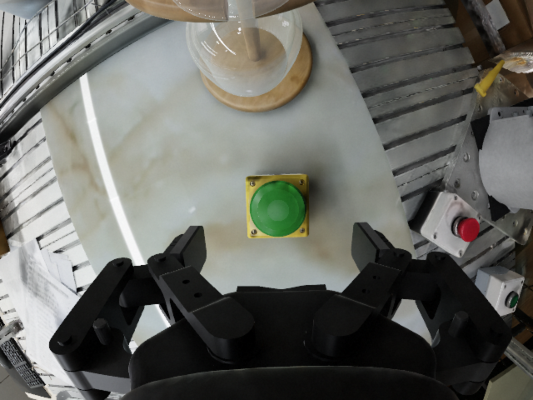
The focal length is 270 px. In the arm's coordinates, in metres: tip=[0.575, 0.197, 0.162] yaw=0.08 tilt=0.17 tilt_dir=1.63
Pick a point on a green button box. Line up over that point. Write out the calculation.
Green button box: pixel (286, 218)
Going straight down, the gripper lands at: (276, 206)
Offset right in the image ≈ 0.010 m
Offset up in the image ≈ -0.013 m
Image right, in the arm's axes = (cos(yaw), sin(yaw)) = (cos(0.08), sin(0.08)) = (0.997, 0.080)
Image up, in the arm's axes = (-sin(yaw), cos(yaw)) = (-0.080, 0.997)
Move = offset right · image right + offset up · image up = 0.010 · (0.997, 0.080) + (-0.013) · (-0.080, 0.997) = (0.011, -0.012) m
Goal = tip + move = (0.575, 0.197) + (0.011, -0.012) = (0.586, 0.185) m
Distance to move = √(0.011² + (-0.012)²) = 0.016 m
Lined up to begin with (within 0.02 m)? 0.016 < 0.02, so yes
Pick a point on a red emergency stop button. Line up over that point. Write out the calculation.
Red emergency stop button: pixel (445, 212)
Going straight down, the gripper lands at: (276, 206)
Offset right in the image ≈ 0.218 m
Offset up in the image ≈ -0.017 m
Image right, in the arm's axes = (cos(yaw), sin(yaw)) = (cos(0.08), sin(0.08)) = (0.997, 0.080)
Image up, in the arm's axes = (-sin(yaw), cos(yaw)) = (-0.080, 0.997)
Move = offset right · image right + offset up · image up = 0.218 · (0.997, 0.080) + (-0.017) · (-0.080, 0.997) = (0.219, 0.000) m
Goal = tip + move = (0.575, 0.197) + (0.219, 0.000) = (0.794, 0.197) m
Distance to move = √(0.219² + 0.000²) = 0.219 m
Lined up to begin with (within 0.02 m)? 0.219 ≥ 0.02, so no
